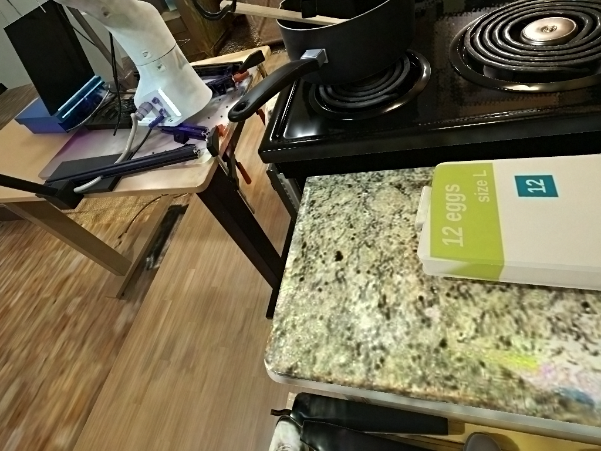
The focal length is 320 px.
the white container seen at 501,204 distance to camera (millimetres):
304
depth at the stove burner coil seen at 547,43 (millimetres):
413
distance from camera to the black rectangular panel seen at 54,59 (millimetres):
1062
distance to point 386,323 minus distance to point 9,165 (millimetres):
-756
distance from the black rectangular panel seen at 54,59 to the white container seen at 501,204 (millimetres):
1364
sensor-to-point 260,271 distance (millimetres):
1187
